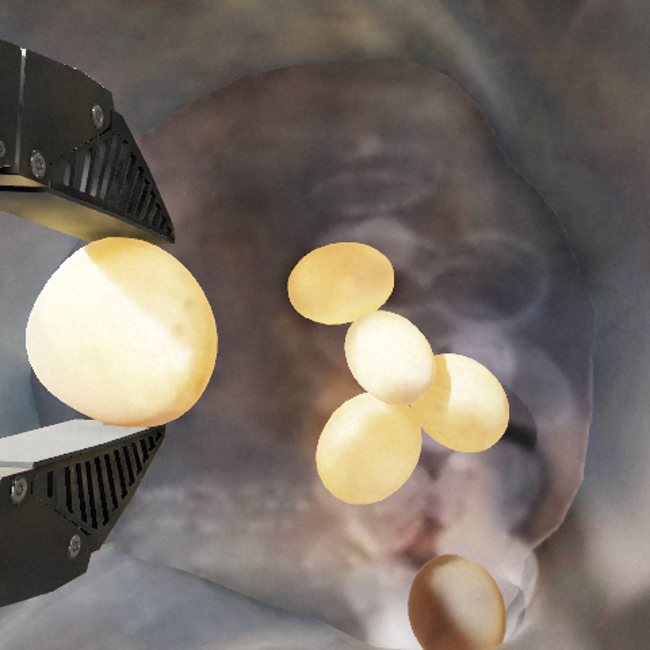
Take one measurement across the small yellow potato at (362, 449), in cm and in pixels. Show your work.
Real size ≈ 4.8 cm
Edges: (319, 436), (415, 465)
Size in pixels = √((415 − 319)² + (465 − 436)²) = 100 px
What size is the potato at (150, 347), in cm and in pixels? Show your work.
Real size ≈ 5.2 cm
Edges: (46, 285), (208, 383)
Size in pixels = √((208 − 46)² + (383 − 285)²) = 189 px
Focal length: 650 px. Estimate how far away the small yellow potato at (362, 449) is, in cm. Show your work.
Distance from the camera = focal length × real size / size in pixels = 650 × 4.8 / 100 = 31.2 cm
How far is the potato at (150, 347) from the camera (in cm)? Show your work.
Distance from the camera = focal length × real size / size in pixels = 650 × 5.2 / 189 = 17.9 cm
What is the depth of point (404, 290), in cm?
33.3
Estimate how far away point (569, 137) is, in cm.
27.6
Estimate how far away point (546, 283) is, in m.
0.335
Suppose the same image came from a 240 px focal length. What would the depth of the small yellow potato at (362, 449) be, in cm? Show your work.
Distance from the camera = focal length × real size / size in pixels = 240 × 4.8 / 100 = 11.5 cm
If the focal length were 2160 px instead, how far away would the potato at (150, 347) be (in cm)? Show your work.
Distance from the camera = focal length × real size / size in pixels = 2160 × 5.2 / 189 = 59.4 cm
